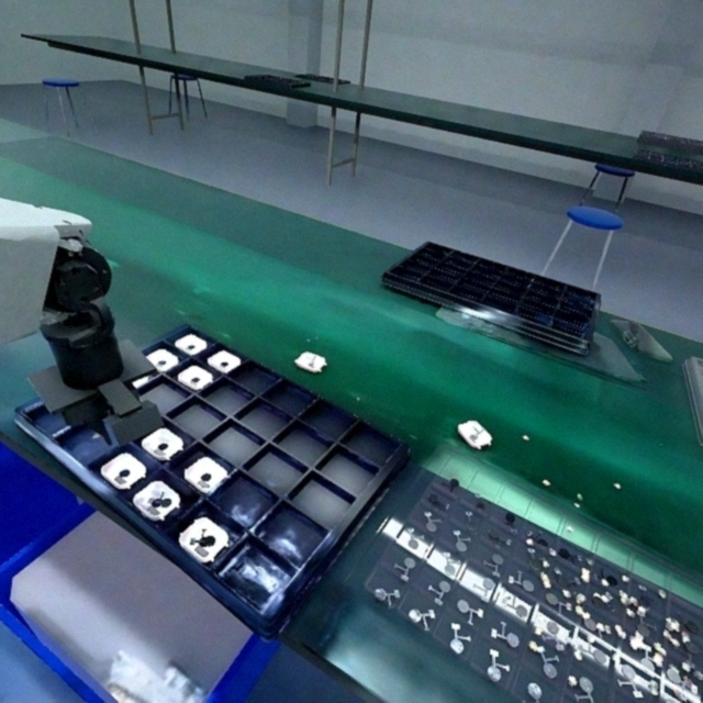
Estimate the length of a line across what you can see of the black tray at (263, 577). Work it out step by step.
True size: about 30.7 cm
Edges: (138, 530), (275, 371)
Apparent size = sqrt((275 - 138)^2 + (530 - 371)^2) = 210 px
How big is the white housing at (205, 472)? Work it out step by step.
True size: about 4.0 cm
Edges: (193, 485), (216, 462)
Apparent size = sqrt((216 - 193)^2 + (485 - 462)^2) = 33 px
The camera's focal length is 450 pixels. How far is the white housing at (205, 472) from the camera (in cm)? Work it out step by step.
Depth = focal length * true size / apparent size = 450 * 4.0 / 33 = 54.5 cm
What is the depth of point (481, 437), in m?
0.710
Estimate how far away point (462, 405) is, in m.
0.770
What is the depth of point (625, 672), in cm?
45.7
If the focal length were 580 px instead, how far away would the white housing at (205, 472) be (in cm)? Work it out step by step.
Depth = focal length * true size / apparent size = 580 * 4.0 / 33 = 70.3 cm
